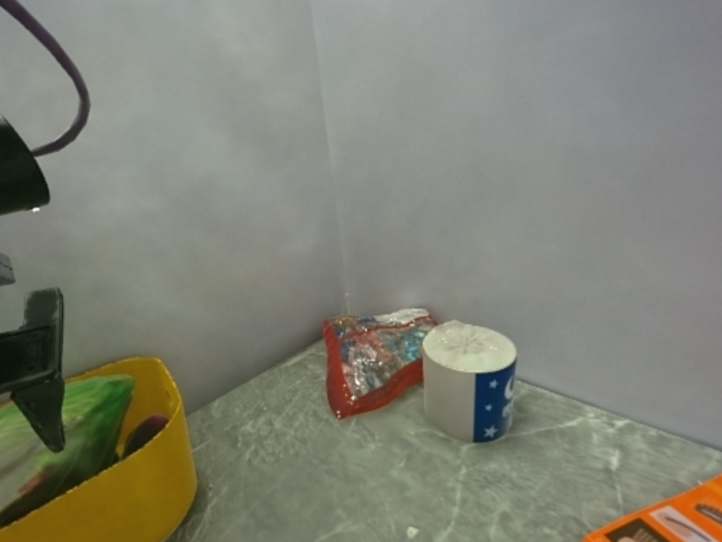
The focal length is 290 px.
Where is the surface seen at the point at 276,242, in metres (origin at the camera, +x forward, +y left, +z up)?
(0.537, 0.162, 0.050)

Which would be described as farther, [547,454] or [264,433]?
[264,433]

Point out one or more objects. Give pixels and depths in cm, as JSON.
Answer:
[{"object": "toilet paper roll", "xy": [455, 354], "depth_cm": 34.3}]

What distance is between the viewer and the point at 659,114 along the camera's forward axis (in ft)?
1.003

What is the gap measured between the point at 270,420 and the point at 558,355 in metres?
0.412

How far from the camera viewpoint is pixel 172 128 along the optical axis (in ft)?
1.306

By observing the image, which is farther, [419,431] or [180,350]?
[180,350]

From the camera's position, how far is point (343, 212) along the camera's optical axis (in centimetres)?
62.7

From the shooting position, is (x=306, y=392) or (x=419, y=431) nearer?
(x=419, y=431)

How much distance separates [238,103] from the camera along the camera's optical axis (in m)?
0.461

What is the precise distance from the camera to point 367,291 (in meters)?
0.643

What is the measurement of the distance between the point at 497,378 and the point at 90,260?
1.645 feet

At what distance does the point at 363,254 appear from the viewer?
0.621 meters

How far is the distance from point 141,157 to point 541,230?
0.527 meters

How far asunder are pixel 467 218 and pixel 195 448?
19.54 inches

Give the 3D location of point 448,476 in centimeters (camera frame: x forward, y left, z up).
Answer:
(30.9, -9.1, -22.2)

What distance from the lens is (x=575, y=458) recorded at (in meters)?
0.322

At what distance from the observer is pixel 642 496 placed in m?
0.281
